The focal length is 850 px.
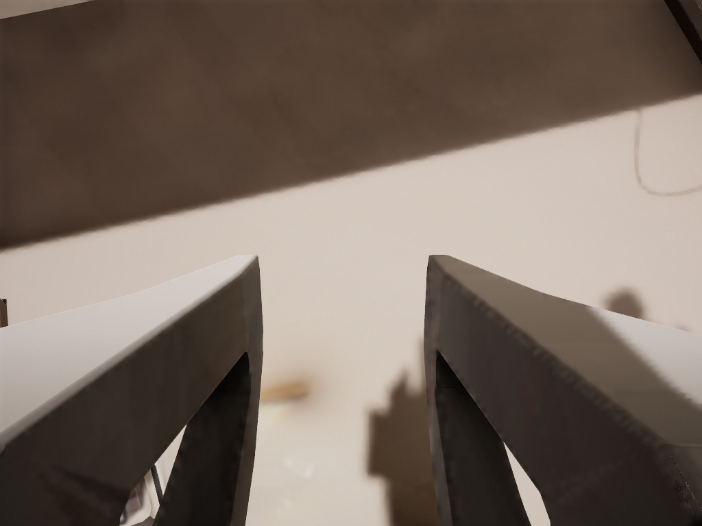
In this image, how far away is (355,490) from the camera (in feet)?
3.15

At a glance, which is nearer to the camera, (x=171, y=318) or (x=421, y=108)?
(x=171, y=318)

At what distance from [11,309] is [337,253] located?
0.42m

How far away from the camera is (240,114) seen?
47.79 inches

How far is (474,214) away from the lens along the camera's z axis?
1128 millimetres

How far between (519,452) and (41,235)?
3.769ft

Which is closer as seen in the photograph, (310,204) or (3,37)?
(310,204)

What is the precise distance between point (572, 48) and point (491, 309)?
1.27 meters

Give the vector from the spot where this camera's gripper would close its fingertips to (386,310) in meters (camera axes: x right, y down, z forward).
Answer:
(0.045, 0.055, 0.952)

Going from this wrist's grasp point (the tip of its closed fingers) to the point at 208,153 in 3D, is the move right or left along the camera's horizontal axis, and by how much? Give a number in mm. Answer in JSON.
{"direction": "left", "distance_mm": 199}

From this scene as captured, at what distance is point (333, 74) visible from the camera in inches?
49.00

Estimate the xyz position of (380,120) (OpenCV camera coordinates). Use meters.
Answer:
(0.041, -0.203, 1.204)

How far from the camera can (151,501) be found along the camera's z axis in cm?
90.4

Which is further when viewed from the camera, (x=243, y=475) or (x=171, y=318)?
(x=243, y=475)

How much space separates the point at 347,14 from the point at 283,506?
0.74 m

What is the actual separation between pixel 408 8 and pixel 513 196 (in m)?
0.37

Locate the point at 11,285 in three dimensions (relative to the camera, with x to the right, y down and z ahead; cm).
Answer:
(-43.7, 2.9, 109.2)

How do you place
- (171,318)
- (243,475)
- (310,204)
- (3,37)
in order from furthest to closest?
(3,37) → (310,204) → (243,475) → (171,318)

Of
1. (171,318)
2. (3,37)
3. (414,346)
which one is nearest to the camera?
(171,318)

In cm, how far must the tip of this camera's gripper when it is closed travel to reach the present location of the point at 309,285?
97.3

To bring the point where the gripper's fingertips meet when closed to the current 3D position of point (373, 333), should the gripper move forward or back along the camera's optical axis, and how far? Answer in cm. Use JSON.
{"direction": "forward", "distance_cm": 93.8}

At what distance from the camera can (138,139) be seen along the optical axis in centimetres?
119.7

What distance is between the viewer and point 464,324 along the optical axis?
3.12 inches

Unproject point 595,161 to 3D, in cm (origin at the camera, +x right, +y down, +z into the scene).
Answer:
(33.6, -13.9, 116.3)

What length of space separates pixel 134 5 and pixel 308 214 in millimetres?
474

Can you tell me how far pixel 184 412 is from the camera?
6.8cm

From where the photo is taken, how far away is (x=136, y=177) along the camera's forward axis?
116.7 centimetres
